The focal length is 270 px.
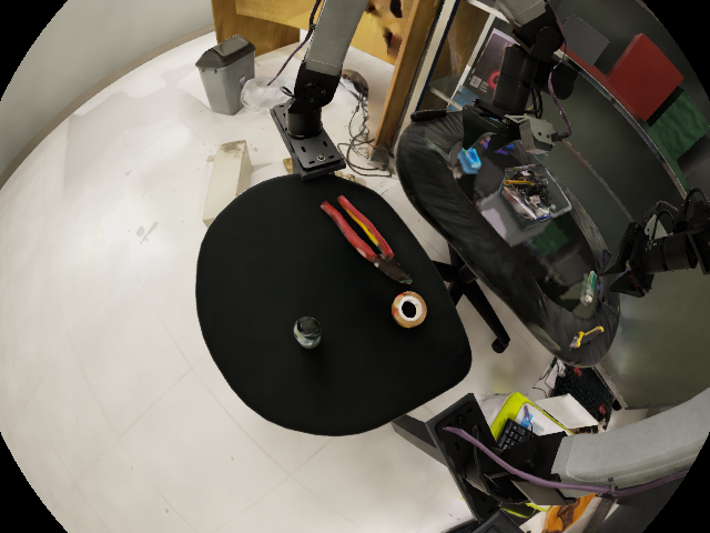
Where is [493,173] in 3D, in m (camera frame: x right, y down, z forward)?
(0.275, -0.184, 0.467)

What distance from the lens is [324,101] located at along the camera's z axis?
360mm

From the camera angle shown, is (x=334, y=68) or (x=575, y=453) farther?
(x=334, y=68)

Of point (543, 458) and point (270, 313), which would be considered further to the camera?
point (270, 313)

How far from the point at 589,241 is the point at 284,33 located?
189.9 centimetres

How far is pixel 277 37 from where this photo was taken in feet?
3.995

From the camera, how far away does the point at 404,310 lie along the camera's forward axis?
38.2cm

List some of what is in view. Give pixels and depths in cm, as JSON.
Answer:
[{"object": "grey trash bin", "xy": [225, 64], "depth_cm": 74.2}, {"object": "clear plastic container", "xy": [513, 185], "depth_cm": 39.0}]

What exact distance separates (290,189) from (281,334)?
232mm

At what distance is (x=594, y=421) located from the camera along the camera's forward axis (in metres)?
0.460

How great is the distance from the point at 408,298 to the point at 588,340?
1.193 ft

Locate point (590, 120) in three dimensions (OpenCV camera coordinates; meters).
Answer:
(0.811, -0.502, 0.576)

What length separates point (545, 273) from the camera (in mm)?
398

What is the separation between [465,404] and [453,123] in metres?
0.538

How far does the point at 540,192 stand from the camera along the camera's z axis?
0.433 m

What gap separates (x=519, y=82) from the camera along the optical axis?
28.2 centimetres

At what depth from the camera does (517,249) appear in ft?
1.331

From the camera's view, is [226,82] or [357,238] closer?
[357,238]
